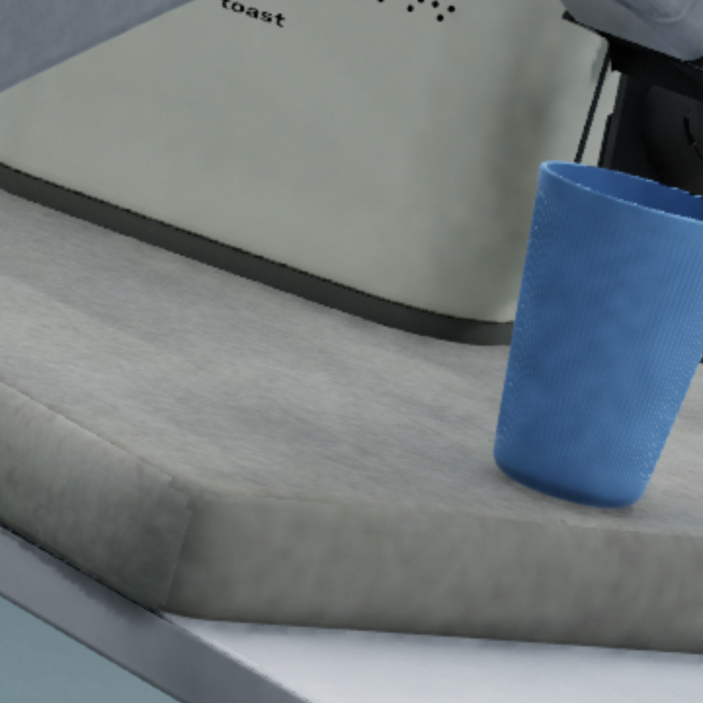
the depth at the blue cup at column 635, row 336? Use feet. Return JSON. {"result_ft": 5.7}
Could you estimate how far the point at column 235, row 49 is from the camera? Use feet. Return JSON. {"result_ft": 6.7}
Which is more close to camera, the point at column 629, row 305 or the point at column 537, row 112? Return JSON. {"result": "point at column 629, row 305"}
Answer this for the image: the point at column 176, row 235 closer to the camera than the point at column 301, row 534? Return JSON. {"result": false}
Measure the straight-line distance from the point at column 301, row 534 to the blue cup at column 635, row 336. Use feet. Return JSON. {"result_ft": 0.5}
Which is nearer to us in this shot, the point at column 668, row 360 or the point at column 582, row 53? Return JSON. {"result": "point at column 668, row 360"}
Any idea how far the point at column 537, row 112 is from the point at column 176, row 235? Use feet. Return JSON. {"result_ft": 0.5}
